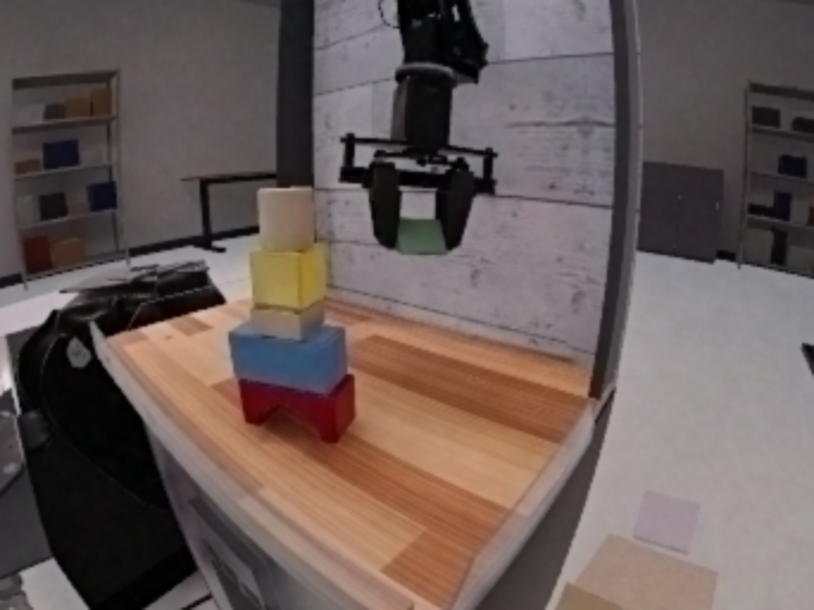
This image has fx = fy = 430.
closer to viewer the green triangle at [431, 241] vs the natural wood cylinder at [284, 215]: The natural wood cylinder
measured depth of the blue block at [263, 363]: 22 cm
